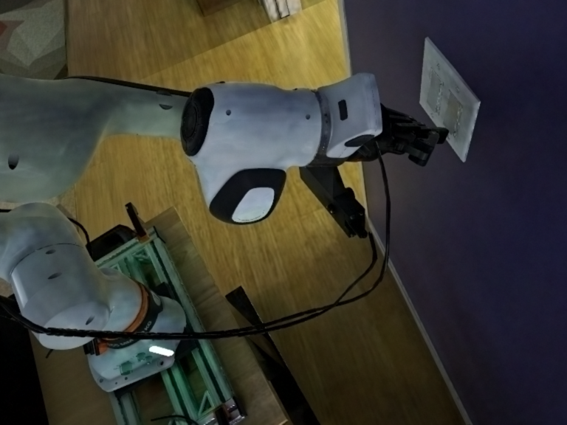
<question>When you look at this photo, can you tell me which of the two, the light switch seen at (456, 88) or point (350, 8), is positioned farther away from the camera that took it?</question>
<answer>point (350, 8)</answer>
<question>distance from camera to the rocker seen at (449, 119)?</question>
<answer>22.8 inches</answer>
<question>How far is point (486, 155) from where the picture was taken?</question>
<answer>20.9 inches</answer>
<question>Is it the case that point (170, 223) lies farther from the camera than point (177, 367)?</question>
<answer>yep</answer>
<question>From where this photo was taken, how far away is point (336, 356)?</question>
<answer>63.6 inches</answer>
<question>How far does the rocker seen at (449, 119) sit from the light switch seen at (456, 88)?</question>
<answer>2.4 inches</answer>
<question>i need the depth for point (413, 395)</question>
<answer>58.8 inches</answer>
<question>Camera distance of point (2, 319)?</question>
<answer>38.4 inches</answer>
